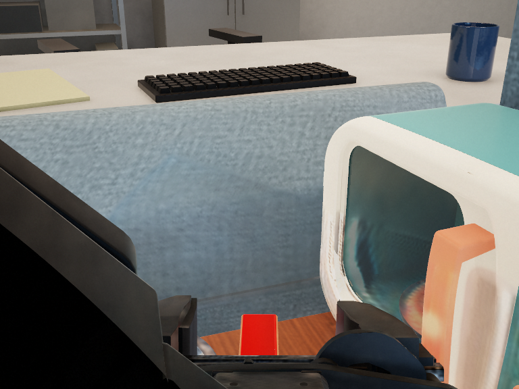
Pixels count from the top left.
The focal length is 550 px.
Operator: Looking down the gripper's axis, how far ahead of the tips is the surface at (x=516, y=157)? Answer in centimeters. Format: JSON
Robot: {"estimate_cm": 4}
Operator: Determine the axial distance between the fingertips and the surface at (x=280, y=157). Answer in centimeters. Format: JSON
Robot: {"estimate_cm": 27}
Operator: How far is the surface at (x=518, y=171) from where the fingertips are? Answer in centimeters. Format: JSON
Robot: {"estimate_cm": 12}
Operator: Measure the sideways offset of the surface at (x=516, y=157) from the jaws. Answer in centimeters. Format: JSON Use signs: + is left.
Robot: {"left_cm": -11}
